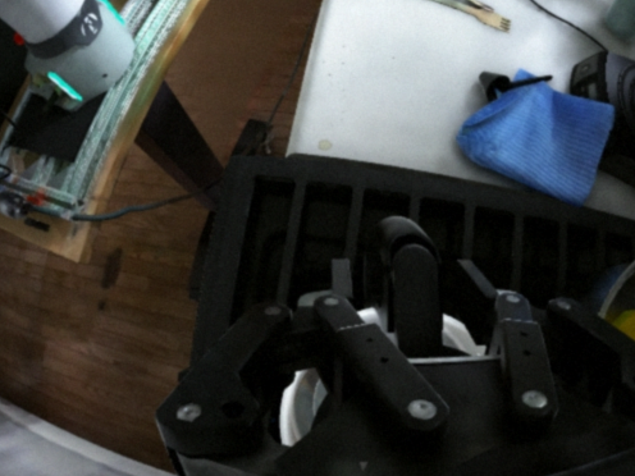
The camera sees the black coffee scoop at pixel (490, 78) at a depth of 363 millimetres.
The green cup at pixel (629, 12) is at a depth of 355 millimetres.
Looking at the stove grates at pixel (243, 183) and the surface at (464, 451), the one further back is the stove grates at pixel (243, 183).
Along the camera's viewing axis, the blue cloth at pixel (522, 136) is 369 millimetres out.
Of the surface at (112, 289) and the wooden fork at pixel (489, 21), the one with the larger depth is the surface at (112, 289).
